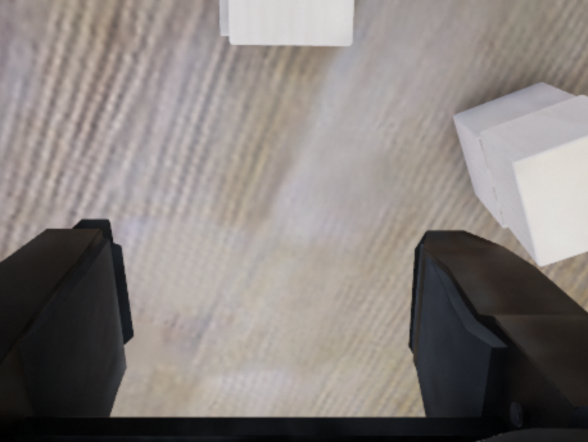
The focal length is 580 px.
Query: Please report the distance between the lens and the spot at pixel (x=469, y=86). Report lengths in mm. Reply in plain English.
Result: It's roughly 185 mm from the lens.
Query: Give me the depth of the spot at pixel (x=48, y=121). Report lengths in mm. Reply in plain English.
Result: Depth: 191 mm.
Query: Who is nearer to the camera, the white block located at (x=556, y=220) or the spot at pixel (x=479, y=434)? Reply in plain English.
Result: The spot at pixel (x=479, y=434) is nearer.
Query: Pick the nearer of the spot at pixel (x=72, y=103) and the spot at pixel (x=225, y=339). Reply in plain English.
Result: It's the spot at pixel (x=72, y=103).
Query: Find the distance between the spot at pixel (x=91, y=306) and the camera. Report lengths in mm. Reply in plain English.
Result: Looks like 83 mm.
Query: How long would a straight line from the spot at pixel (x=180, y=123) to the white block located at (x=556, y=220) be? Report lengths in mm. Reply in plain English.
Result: It comes to 118 mm.
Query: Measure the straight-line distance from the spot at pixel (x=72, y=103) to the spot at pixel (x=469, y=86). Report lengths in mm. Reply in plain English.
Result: Somewhere around 129 mm.
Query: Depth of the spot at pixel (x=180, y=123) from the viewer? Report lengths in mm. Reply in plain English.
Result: Its depth is about 191 mm.
